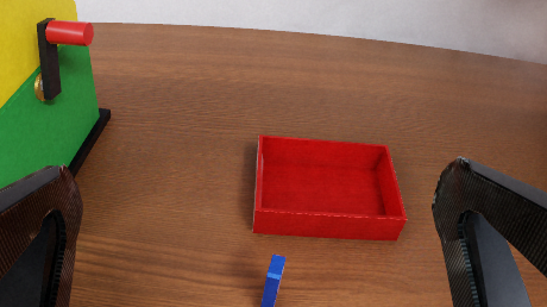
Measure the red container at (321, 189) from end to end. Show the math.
True size ≈ 12.1 cm
Endpoints: (255, 183), (400, 194)
Size in the image = √((400 − 255)² + (194 − 183)²) = 145 px
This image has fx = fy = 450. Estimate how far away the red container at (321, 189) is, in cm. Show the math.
Depth = focal length × true size / size in the image = 450 × 12.1 / 145 = 37.6 cm
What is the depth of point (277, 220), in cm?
33.8
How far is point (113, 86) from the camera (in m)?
0.505
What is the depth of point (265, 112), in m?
0.476
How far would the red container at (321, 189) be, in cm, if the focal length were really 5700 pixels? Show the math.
Depth = focal length × true size / size in the image = 5700 × 12.1 / 145 = 475.7 cm
